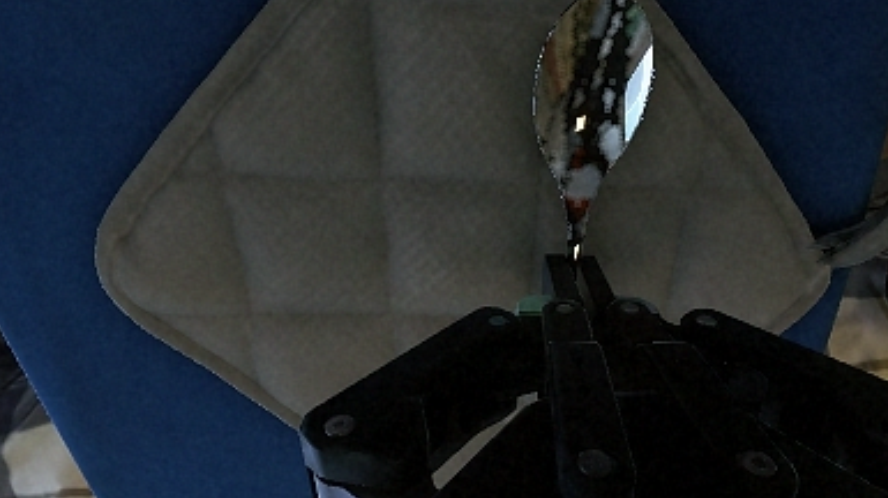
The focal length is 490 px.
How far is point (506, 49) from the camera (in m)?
0.148
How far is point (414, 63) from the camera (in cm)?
14.9
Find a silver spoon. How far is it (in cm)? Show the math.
Pixel: (605, 63)
Edge pixels: (533, 112), (629, 144)
Size in pixels = √((629 - 533)² + (144 - 112)²) = 101 px
Physical size ≈ 3.1 cm
Distance from the camera = focal length · physical size / size in pixels = 490 · 3.1 / 101 = 15.0 cm
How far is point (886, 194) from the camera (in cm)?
69.9
